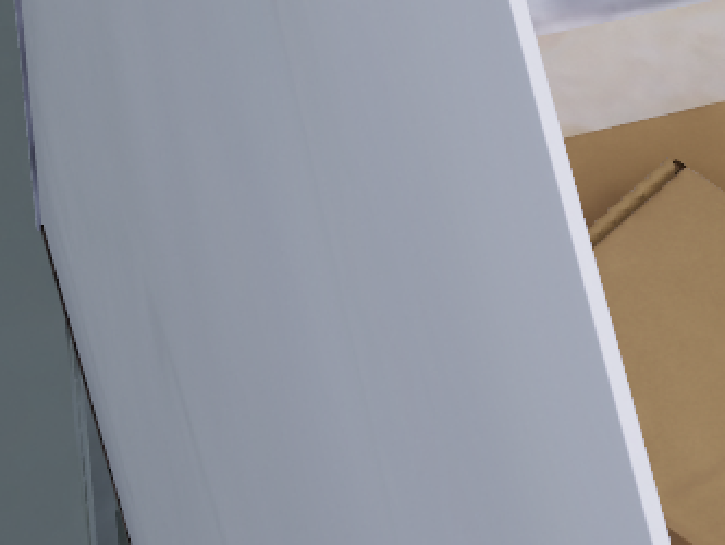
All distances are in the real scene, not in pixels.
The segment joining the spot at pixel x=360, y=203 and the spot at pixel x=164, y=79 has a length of 0.35 m.
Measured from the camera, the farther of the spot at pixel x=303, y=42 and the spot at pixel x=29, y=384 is the spot at pixel x=29, y=384.
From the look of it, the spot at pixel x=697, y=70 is 1.94 m from the camera.
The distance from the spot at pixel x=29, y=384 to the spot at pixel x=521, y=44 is 2.01 m.
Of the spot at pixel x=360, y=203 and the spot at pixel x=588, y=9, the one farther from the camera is the spot at pixel x=588, y=9.
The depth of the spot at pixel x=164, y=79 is 1.50 m.
